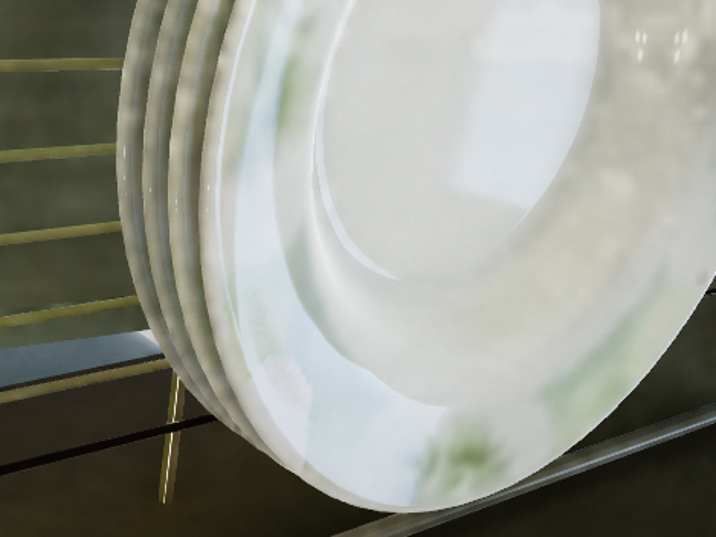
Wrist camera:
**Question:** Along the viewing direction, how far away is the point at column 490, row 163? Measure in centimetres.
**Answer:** Roughly 32.6 cm from the viewpoint.

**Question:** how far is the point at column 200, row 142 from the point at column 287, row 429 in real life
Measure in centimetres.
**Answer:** ~6.7 cm

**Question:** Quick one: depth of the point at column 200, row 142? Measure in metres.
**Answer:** Around 0.235 m.

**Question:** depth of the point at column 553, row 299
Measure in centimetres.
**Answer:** I'd estimate 34.2 cm.

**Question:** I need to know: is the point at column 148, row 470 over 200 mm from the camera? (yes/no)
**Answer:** yes

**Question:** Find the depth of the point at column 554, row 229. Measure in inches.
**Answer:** The point at column 554, row 229 sits about 13.7 in away.

